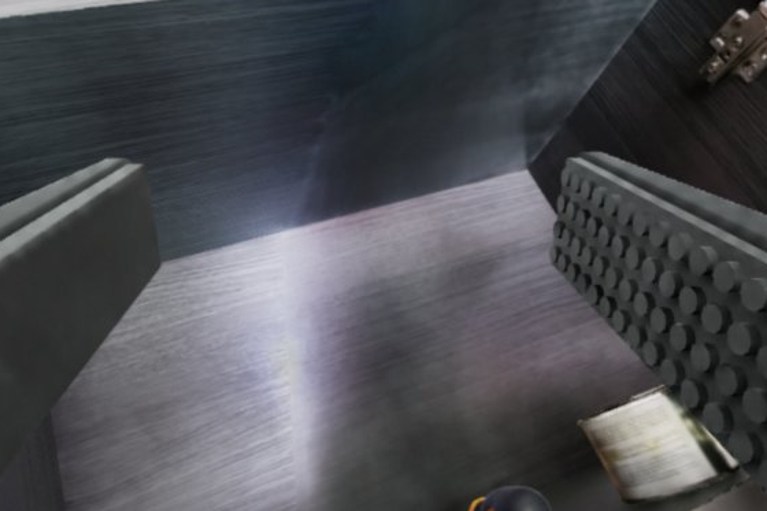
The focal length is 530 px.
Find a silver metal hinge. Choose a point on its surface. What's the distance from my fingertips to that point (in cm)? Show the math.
Where the fingertips would meet: at (351, 195), depth ~ 10.8 cm
Silver metal hinge: at (734, 50), depth ~ 39.1 cm
Forward = object depth - fingertip depth = 39.1 - 10.8 = 28.3 cm
Right of the fingertips ~ 29.4 cm
Down from the fingertips ~ -13.8 cm
Total distance = sqrt(forward**2 + right**2 + down**2) = sqrt(28.3**2 + 29.4**2 + (-13.8)**2) = 43.1 cm
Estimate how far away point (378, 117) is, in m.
0.450
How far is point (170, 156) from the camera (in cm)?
39.7
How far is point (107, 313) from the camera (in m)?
0.077
